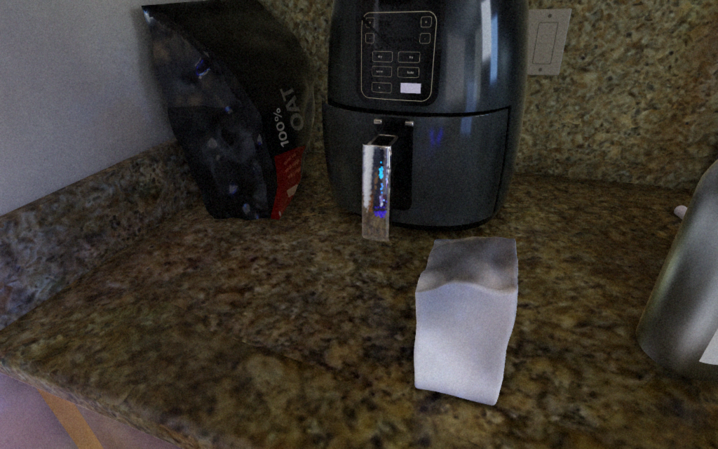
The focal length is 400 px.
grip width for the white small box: 7.0cm
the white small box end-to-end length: 13.6cm
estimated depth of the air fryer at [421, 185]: 51.3cm
